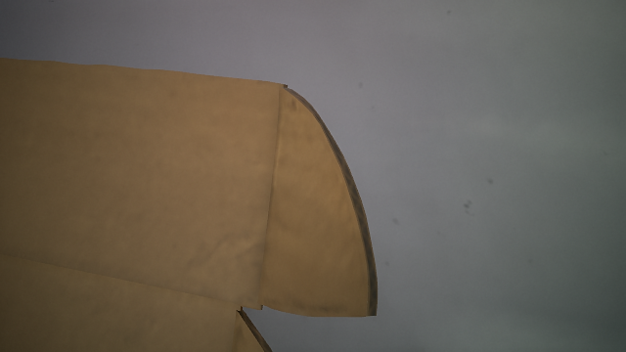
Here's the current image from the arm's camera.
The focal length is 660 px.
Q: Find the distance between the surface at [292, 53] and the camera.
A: 11.8 inches.
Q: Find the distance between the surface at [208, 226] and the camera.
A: 5.6 inches.
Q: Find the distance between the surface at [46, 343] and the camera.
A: 6.1 inches.
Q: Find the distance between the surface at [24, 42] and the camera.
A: 13.6 inches.
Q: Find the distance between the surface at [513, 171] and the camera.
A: 9.9 inches.
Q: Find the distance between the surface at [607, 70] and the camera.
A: 10.2 inches.
